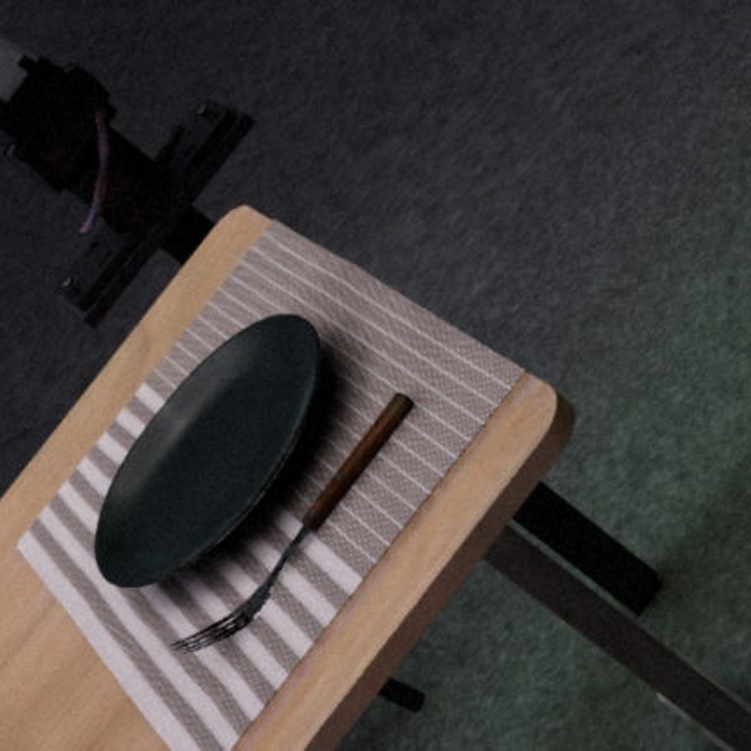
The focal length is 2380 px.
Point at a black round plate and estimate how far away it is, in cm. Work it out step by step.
Pixel: (192, 442)
Opposite edges: (108, 582), (313, 326)
Size in pixels = √((313 − 108)² + (582 − 326)²) = 328 px
True size ≈ 21.0 cm
Depth = focal length × true size / size in pixels = 2380 × 21.0 / 328 = 152.4 cm
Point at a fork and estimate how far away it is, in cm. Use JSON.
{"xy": [395, 407], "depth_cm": 143.8}
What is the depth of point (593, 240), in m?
2.69
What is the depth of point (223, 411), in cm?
159.9
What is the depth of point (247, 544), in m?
1.49
